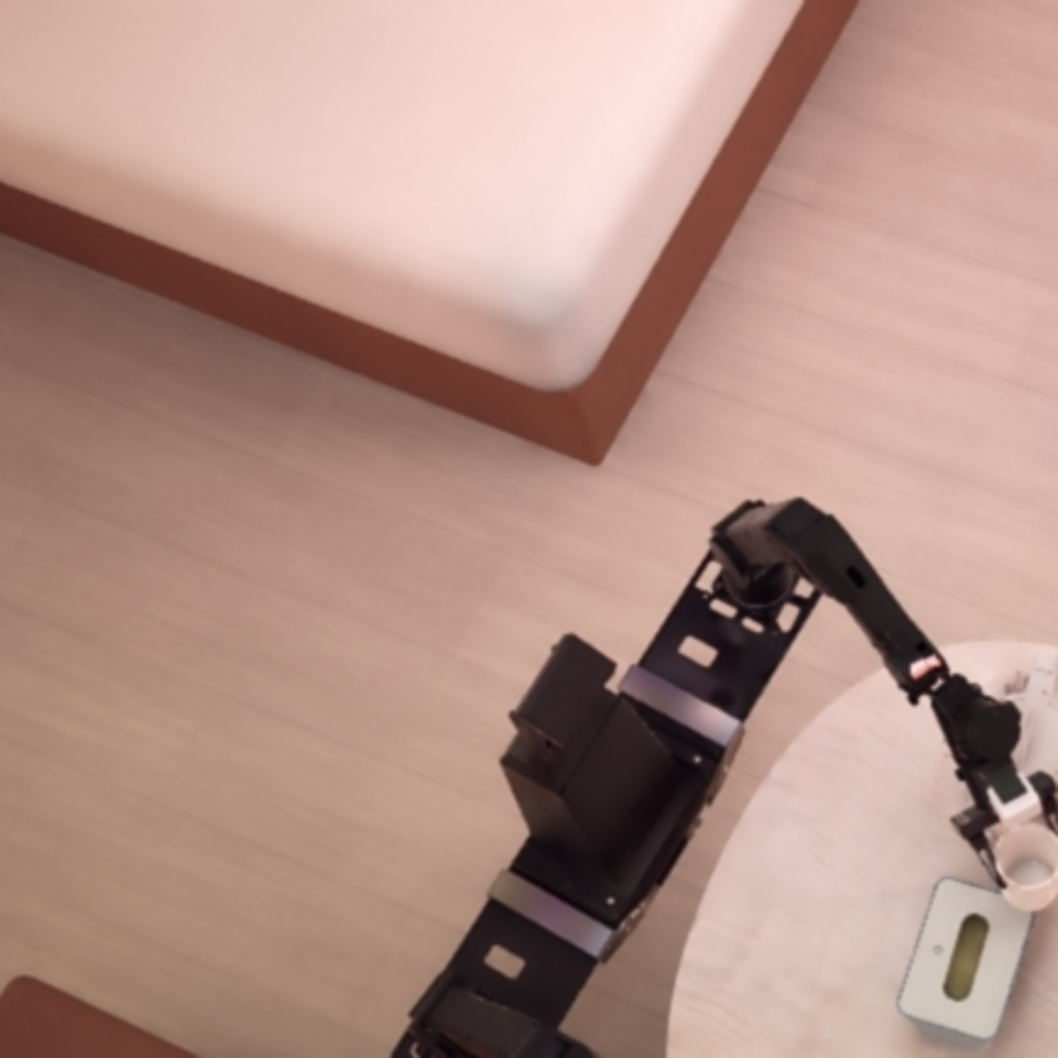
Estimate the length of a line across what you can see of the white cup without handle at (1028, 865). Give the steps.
Real size ≈ 10.0 cm
Edge pixels: (1028, 822), (1028, 910)
Size in the image = 910 - 822 = 88 px
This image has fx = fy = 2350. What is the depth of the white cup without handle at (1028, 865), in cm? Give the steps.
Depth = focal length · real size / size in the image = 2350 · 10.0 / 88 = 267.0 cm
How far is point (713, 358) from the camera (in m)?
3.921
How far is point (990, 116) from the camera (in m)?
4.094
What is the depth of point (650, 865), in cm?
280.0
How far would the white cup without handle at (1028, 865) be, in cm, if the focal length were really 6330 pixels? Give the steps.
Depth = focal length · real size / size in the image = 6330 · 10.0 / 88 = 719.3 cm
